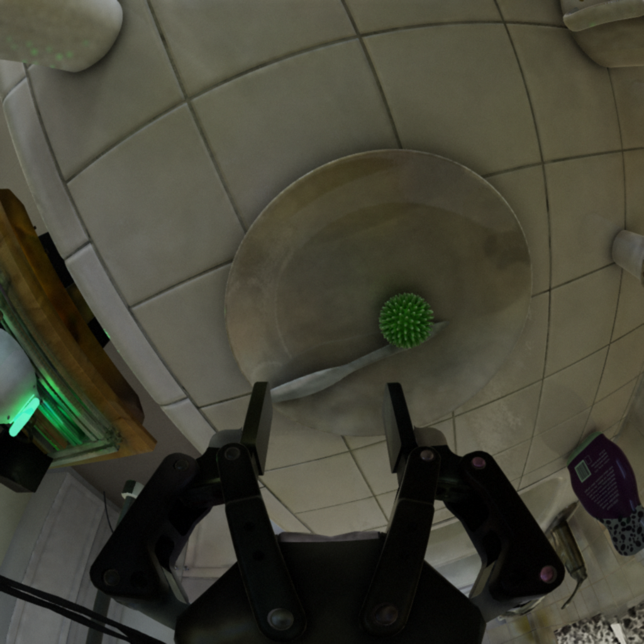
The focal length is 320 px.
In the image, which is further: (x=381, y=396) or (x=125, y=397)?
(x=125, y=397)

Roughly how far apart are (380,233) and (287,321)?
3.40 inches

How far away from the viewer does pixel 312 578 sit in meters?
0.065

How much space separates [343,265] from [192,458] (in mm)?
150

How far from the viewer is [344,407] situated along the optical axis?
25.5 centimetres

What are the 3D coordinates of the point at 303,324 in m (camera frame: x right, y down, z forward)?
(-0.013, 0.002, 0.226)

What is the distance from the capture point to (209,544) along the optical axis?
4.440ft

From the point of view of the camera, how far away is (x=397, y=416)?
12.0 cm

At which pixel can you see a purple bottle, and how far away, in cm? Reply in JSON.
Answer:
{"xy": [610, 497], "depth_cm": 28.0}

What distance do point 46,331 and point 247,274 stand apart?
45.8 centimetres

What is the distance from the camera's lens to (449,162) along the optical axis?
6.07 inches

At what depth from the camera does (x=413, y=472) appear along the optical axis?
94 mm

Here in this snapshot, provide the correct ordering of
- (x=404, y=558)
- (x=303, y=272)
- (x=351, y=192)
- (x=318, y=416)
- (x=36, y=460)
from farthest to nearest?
(x=36, y=460) → (x=318, y=416) → (x=303, y=272) → (x=351, y=192) → (x=404, y=558)

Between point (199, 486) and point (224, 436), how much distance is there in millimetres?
23

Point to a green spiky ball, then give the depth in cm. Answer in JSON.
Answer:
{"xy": [411, 316], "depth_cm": 19.6}

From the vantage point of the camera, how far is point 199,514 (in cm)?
9.9

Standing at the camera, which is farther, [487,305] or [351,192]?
[487,305]

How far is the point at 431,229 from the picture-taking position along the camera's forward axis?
7.70 inches

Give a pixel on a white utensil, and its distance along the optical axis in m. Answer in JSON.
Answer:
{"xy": [324, 377], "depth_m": 0.227}

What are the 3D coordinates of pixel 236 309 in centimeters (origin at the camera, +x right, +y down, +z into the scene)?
(-5.3, -0.8, 19.6)
